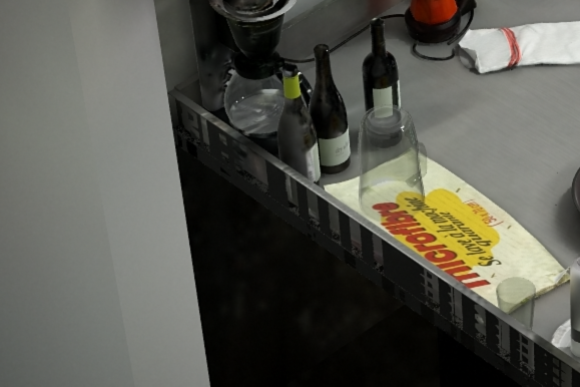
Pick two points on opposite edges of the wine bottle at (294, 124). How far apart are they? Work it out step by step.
Real size ≈ 7.2 cm
Edges: (277, 126), (313, 123)
Size in pixels = √((313 − 277)² + (126 − 123)²) = 36 px
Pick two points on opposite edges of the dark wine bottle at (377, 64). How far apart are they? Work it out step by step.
Real size ≈ 6.9 cm
Edges: (362, 65), (396, 63)
Size in pixels = √((396 − 362)² + (65 − 63)²) = 34 px
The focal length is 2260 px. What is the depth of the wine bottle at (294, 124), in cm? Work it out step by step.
Depth = focal length × real size / size in pixels = 2260 × 7.2 / 36 = 452.0 cm
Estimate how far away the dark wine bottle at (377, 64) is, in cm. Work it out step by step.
Depth = focal length × real size / size in pixels = 2260 × 6.9 / 34 = 458.6 cm
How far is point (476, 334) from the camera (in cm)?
425.5
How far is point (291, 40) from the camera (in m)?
4.895
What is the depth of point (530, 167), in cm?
462.3
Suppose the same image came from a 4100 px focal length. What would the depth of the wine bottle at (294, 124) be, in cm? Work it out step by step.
Depth = focal length × real size / size in pixels = 4100 × 7.2 / 36 = 820.0 cm
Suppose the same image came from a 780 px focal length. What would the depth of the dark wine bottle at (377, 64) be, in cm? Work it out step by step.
Depth = focal length × real size / size in pixels = 780 × 6.9 / 34 = 158.3 cm
